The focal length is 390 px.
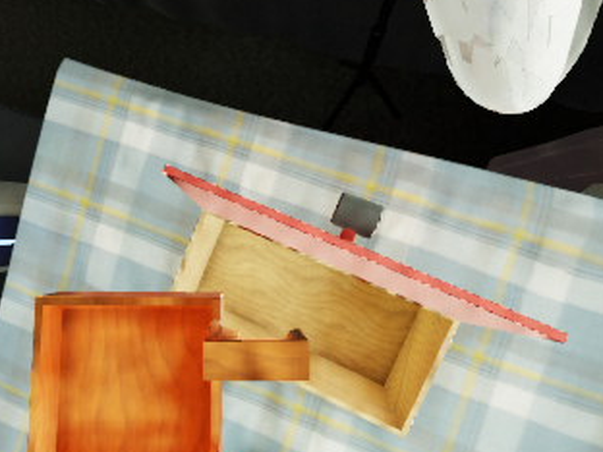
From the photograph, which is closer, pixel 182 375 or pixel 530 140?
pixel 182 375

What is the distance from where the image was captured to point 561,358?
30.2cm

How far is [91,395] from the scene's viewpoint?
4.59 inches

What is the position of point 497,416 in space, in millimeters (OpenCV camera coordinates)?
(134, 134, 304)

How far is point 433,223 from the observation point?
0.301 meters

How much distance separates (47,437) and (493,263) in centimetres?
28.6

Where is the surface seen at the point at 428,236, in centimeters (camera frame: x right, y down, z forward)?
(8.8, 0.7, 30.2)

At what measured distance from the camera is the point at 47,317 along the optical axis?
0.350 feet

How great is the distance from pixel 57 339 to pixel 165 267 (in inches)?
7.80

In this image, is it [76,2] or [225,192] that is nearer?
[225,192]

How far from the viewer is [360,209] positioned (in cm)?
16.4

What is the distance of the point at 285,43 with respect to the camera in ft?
3.409

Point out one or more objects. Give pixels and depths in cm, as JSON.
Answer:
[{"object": "box", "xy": [399, 313], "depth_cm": 29.7}, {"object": "basket", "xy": [147, 410], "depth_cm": 11.9}]

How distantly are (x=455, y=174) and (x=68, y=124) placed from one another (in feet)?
1.026

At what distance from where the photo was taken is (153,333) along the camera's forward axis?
12.1cm

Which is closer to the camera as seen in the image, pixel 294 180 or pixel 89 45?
pixel 294 180

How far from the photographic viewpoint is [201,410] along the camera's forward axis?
0.401 feet

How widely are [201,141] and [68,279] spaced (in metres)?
0.166
